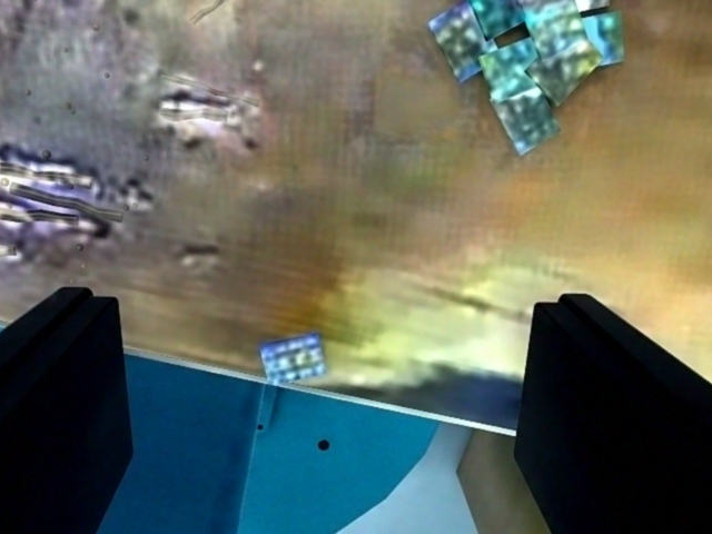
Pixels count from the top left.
<question>Which is further into the scene, the small rectangular slab at pixel 298,359 or the point at 582,320? Answer in a sentence.</question>
<answer>I think the small rectangular slab at pixel 298,359.</answer>
<question>How far apart, point to point, are the point at 377,418 and the small rectangular slab at pixel 298,359? Give it in mm. Tell me briefly.</question>
<answer>Somewhere around 577mm.</answer>
<question>How far does the loose circuit board at pixel 532,117 lie from the point of view of this shot? Give it in mm. Tell me briefly.</question>
<answer>About 92mm.</answer>
<question>Need depth of the point at 567,480 from the camera. Give it in mm. Tell me briefly.</question>
<answer>Looks like 62mm.</answer>
<question>Estimate the depth separation of the point at 361,428 relative to the point at 104,308. Give it in mm. Tell me briefly.</question>
<answer>Estimated 592mm.</answer>
